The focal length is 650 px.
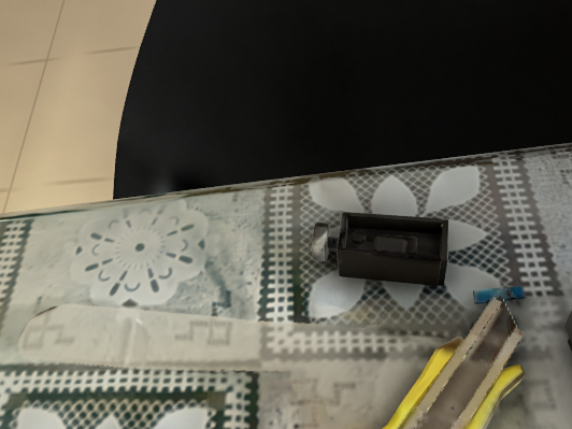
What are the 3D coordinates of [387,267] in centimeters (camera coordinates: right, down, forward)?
(4.8, 2.5, 31.9)

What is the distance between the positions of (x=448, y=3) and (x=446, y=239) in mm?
520

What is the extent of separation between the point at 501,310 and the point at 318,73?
523 millimetres

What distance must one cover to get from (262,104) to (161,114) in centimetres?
14.9

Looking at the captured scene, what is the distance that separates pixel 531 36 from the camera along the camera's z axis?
759 millimetres

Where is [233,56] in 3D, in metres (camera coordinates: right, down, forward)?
(-0.058, -0.176, 0.710)

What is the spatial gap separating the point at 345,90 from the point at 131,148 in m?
0.317

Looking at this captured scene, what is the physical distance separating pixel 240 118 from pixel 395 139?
0.712 feet

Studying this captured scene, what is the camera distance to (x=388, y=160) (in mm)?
829

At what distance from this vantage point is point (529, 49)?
0.767m

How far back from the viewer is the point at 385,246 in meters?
0.322

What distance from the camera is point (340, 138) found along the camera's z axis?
2.669 ft

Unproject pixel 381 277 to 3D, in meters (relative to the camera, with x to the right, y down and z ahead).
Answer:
(0.046, 0.031, 0.328)

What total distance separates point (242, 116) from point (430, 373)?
486mm

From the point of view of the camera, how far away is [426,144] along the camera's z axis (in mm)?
829

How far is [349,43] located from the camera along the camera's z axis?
30.42 inches

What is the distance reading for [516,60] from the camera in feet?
2.554

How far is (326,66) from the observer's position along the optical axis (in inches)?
30.66
